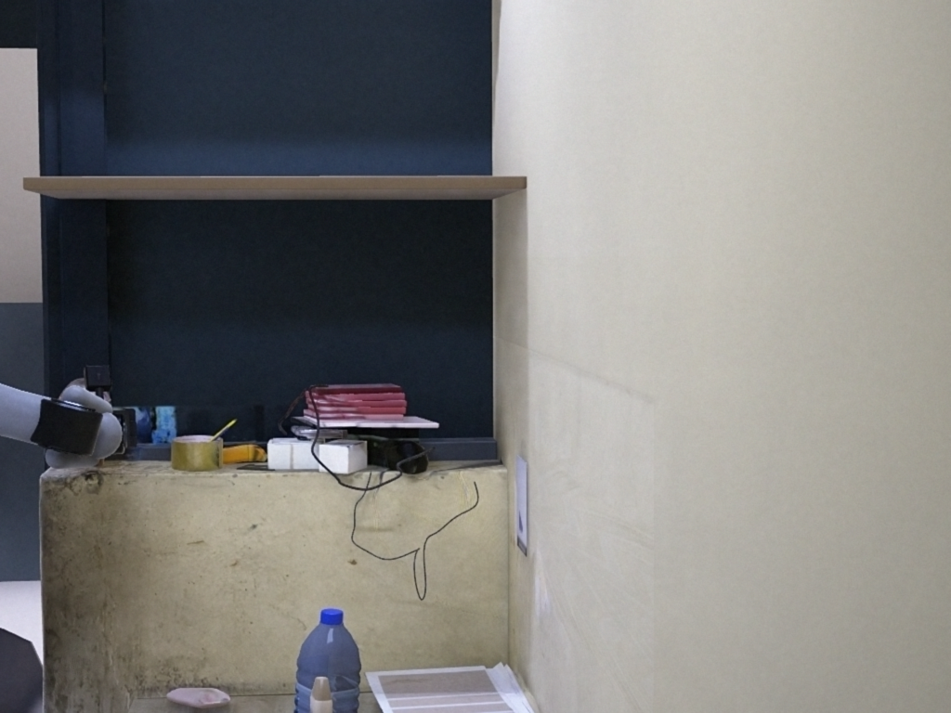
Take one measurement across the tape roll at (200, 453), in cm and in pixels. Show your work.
Actual size ≈ 8.6 cm
Opposite edges: (172, 453), (222, 453)
Size in pixels = 222 - 172 = 50 px
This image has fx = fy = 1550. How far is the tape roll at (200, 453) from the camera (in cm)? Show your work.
Distance = focal length × actual size / size in pixels = 1550 × 8.6 / 50 = 266.6 cm
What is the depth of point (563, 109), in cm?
207.3
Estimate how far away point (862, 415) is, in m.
0.972
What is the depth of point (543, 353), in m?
2.266
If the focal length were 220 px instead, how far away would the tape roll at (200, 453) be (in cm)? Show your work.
Distance = focal length × actual size / size in pixels = 220 × 8.6 / 50 = 37.8 cm
